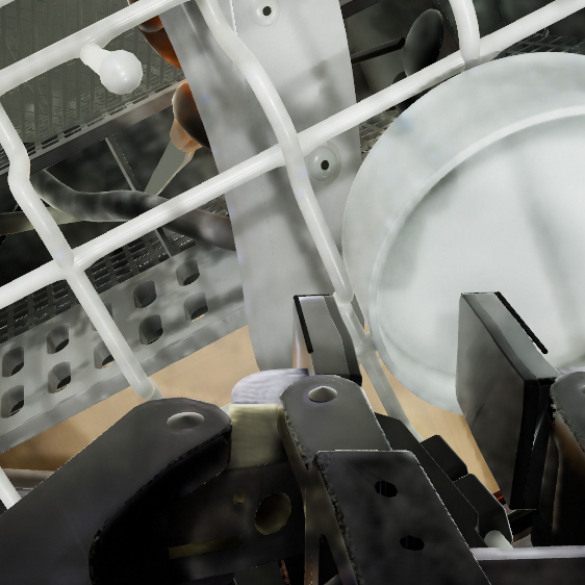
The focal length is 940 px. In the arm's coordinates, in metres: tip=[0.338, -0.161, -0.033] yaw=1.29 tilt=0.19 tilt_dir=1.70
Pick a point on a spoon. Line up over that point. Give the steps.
Spoon: pixel (427, 37)
Spot straight below the gripper: (375, 325)
Gap right in the image ≈ 0.095 m
Gap up in the image ≈ 0.045 m
Image right, in the arm's axes = (cos(yaw), sin(yaw)) = (cos(1.29), sin(1.29)) = (0.277, 0.961)
Image up, in the arm's axes = (-sin(yaw), cos(yaw)) = (-0.961, 0.277)
Move = gap right × image right + gap up × image up = 0.095 × (0.277, 0.961) + 0.045 × (-0.961, 0.277) = (-0.017, 0.104) m
Goal = tip + move = (0.338, -0.161) + (-0.017, 0.104) = (0.321, -0.057) m
Distance to move = √((-0.017)² + 0.104²) = 0.105 m
Lined up before the move (within 0.02 m)? 0.105 ≥ 0.02, so no
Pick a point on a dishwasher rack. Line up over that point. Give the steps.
Dishwasher rack: pixel (298, 79)
Spot straight below the gripper: (375, 325)
Gap right in the image ≈ -0.001 m
Gap up in the image ≈ 0.042 m
Image right, in the arm's axes = (cos(yaw), sin(yaw)) = (cos(1.29), sin(1.29)) = (0.277, 0.961)
Image up, in the arm's axes = (-sin(yaw), cos(yaw)) = (-0.961, 0.277)
Move = gap right × image right + gap up × image up = -0.001 × (0.277, 0.961) + 0.042 × (-0.961, 0.277) = (-0.041, 0.011) m
Goal = tip + move = (0.338, -0.161) + (-0.041, 0.011) = (0.297, -0.150) m
Distance to move = √((-0.041)² + 0.011²) = 0.042 m
Lined up before the move (within 0.02 m)? 0.042 ≥ 0.02, so no
